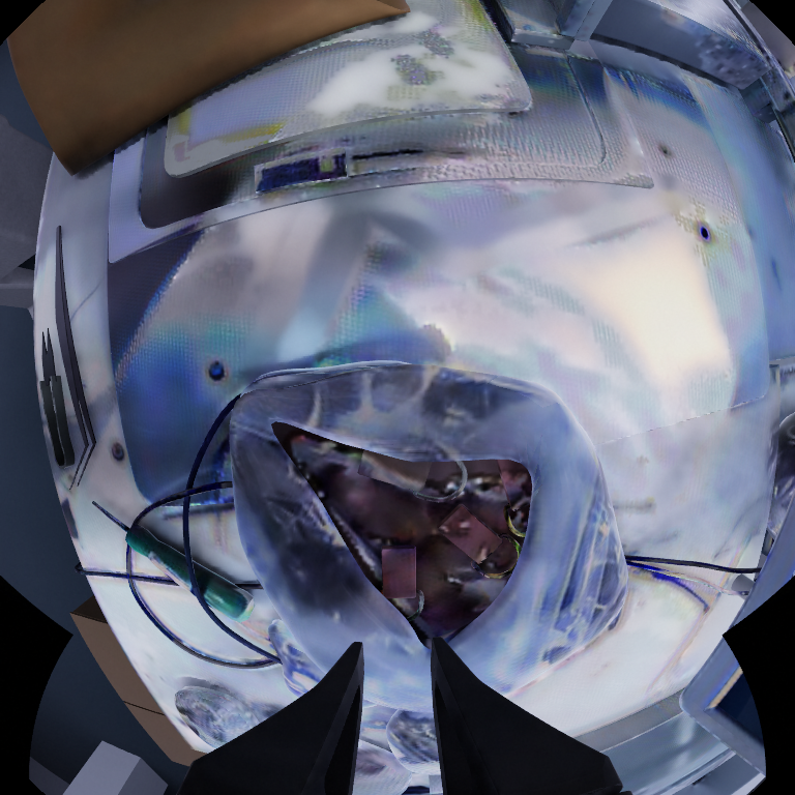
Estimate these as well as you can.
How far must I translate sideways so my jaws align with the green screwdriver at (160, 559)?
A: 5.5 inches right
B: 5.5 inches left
B
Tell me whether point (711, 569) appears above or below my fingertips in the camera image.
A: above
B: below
A
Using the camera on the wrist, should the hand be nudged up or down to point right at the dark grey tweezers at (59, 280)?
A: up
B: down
A
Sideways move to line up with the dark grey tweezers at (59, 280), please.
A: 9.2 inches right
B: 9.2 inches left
B
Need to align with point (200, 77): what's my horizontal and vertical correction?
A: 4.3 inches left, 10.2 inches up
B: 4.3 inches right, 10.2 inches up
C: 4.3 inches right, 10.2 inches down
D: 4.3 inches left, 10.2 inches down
A
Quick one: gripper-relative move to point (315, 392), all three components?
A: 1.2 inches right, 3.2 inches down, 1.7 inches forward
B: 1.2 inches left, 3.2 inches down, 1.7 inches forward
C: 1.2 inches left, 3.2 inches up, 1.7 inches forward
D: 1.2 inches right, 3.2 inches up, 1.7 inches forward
C
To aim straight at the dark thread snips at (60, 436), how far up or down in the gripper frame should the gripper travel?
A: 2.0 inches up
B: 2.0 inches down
A
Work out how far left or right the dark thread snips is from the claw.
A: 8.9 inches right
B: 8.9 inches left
B
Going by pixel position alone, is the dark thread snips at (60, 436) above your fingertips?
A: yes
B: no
A
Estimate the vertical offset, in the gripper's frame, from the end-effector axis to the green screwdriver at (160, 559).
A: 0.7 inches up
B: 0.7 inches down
B
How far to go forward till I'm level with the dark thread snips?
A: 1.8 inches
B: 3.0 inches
B
